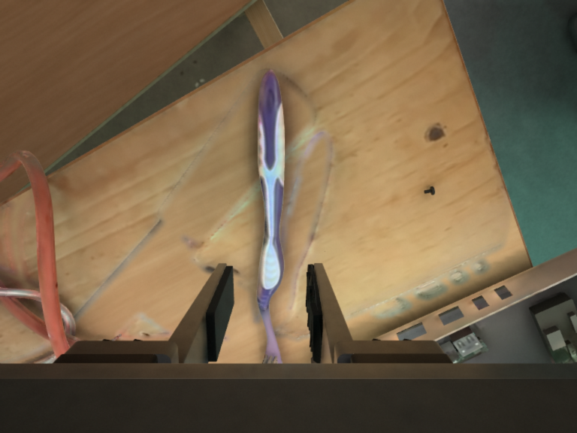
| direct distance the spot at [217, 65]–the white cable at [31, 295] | 0.751 metres |
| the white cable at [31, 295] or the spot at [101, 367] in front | The spot at [101, 367] |
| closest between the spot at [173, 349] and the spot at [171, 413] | The spot at [171, 413] |
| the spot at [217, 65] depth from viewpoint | 0.875 metres |
